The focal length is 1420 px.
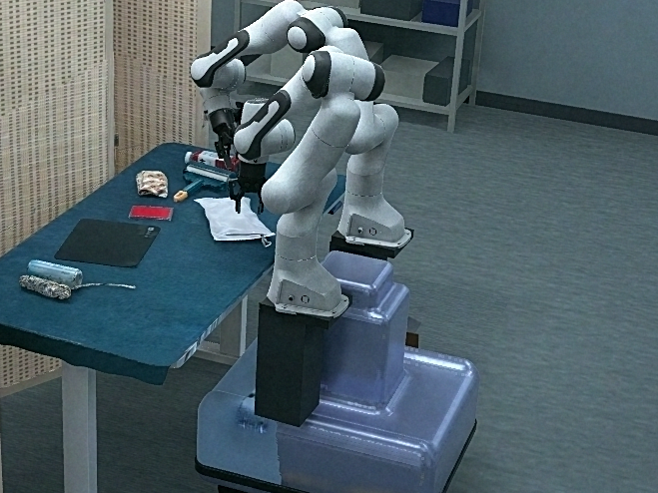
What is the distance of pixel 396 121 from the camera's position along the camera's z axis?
4211mm

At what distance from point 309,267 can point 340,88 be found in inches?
20.46

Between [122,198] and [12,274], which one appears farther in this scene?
[122,198]

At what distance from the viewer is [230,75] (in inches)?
171.22

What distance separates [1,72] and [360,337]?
1.342m

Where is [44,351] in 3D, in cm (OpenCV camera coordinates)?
(-73.9, 27.4, 368.0)

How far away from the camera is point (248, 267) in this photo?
13.385 feet

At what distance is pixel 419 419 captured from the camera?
407.6 centimetres

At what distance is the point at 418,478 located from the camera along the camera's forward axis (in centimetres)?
391.8

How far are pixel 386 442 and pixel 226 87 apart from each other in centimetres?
122.6

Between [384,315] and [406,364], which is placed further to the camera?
[406,364]

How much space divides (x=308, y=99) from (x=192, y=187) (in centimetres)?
90.7

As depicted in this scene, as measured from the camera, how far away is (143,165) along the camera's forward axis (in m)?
4.729

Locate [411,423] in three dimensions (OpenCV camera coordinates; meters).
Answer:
(0.237, 0.507, 4.054)

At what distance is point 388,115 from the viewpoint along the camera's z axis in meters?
4.173

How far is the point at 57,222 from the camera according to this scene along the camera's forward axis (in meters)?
4.283

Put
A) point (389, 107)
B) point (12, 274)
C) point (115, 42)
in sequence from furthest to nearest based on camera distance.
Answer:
point (115, 42) > point (389, 107) > point (12, 274)
